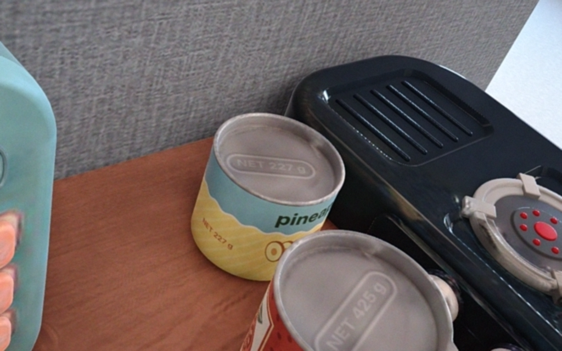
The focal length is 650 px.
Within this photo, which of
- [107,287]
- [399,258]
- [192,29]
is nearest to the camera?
[399,258]

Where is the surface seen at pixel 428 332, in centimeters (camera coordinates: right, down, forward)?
(5.3, 5.6, 23.4)

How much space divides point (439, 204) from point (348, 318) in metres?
0.131

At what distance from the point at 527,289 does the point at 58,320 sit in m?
0.218

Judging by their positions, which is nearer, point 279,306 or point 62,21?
point 279,306

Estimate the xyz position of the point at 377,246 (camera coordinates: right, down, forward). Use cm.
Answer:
(3.7, 2.7, 25.2)

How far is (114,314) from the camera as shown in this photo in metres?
0.288

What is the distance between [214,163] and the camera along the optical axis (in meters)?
0.302

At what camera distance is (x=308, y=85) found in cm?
38.9

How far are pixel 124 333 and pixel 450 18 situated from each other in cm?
36.4

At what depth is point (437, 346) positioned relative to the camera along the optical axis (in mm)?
228

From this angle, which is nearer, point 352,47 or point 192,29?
point 192,29

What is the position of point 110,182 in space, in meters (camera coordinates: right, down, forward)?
(-0.090, 0.004, 0.346)

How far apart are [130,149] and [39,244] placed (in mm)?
173

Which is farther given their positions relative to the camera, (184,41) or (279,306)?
(184,41)

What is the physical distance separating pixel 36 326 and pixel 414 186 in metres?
0.200

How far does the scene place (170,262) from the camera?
318 millimetres

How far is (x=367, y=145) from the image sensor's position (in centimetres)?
36.1

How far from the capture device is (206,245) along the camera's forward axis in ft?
1.060

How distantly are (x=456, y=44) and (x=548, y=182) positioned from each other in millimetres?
199

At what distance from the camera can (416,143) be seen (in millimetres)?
380

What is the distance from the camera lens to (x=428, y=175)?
0.357 m

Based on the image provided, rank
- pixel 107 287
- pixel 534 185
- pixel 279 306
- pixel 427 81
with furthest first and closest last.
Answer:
pixel 427 81 > pixel 534 185 > pixel 107 287 > pixel 279 306
